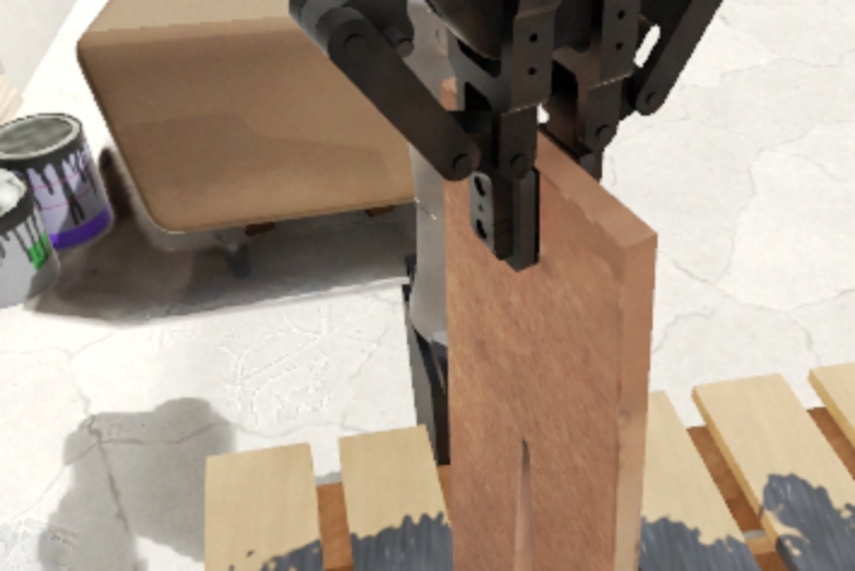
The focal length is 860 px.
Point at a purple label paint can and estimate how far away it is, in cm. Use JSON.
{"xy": [73, 208], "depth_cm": 164.0}
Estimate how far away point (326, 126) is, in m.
1.322
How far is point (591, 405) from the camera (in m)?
0.265
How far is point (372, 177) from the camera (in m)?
1.398
